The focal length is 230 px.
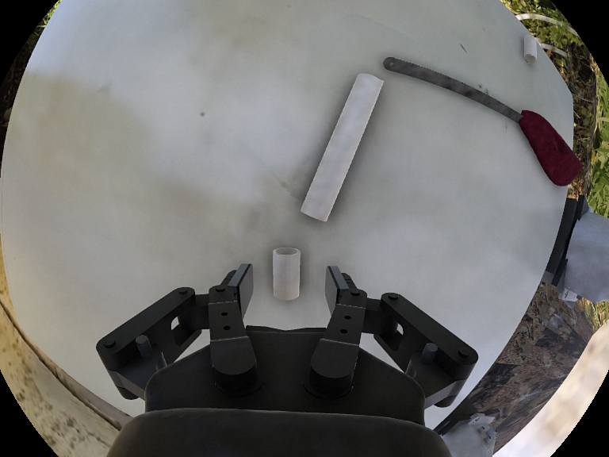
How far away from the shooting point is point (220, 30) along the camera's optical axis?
0.131 metres

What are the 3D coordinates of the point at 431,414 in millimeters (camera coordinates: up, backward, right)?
(-297, -244, 203)

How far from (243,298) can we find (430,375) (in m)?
0.100

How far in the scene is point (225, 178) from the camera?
0.519 ft

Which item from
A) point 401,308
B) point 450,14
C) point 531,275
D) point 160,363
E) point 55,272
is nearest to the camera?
point 160,363

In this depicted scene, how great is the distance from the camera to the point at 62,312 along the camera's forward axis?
0.171m

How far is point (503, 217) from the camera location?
181 mm

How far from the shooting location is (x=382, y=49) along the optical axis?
14.3cm

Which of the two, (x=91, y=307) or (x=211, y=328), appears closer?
(x=211, y=328)

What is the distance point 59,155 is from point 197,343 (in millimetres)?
250

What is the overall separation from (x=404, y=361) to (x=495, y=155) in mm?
214

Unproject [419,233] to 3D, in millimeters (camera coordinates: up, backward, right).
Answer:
(-4, -177, 96)

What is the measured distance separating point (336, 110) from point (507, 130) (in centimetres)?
19.4

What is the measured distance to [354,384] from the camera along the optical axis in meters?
0.054

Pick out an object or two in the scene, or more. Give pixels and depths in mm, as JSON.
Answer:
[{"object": "short white pipe segment", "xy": [289, 258], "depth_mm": 154}, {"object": "long white pipe", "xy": [342, 154], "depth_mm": 141}, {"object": "cloth-wrapped hacksaw blade", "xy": [541, 135], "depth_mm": 147}]

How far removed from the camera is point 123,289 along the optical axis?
6.69 inches

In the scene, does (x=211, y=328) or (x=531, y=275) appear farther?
(x=531, y=275)

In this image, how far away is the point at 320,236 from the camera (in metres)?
0.171
